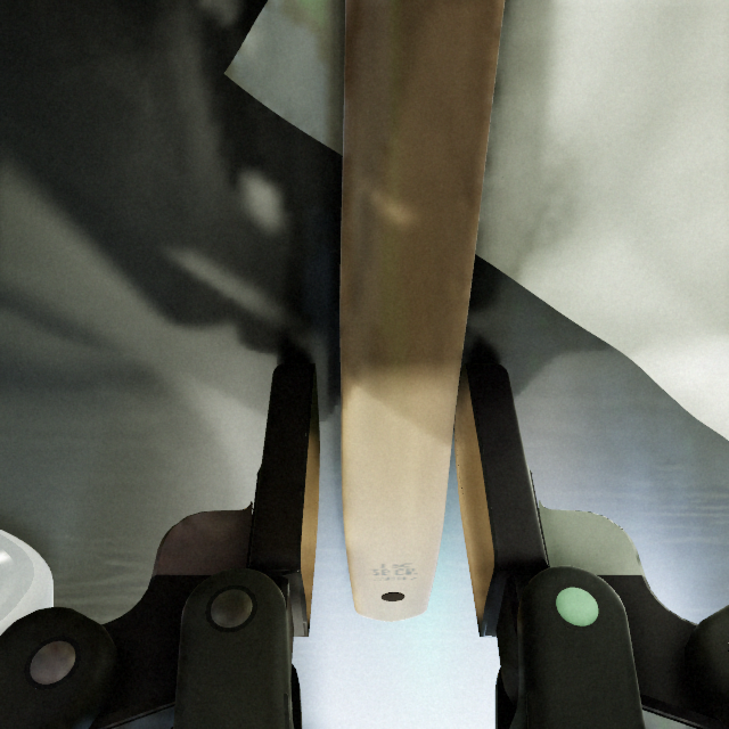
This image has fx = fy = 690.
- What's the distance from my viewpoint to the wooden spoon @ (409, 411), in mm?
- ~116mm
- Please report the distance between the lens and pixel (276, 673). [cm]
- ~7.3cm
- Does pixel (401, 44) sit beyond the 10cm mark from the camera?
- no
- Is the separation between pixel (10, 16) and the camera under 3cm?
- no
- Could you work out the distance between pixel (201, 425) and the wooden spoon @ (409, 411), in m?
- ~0.040m
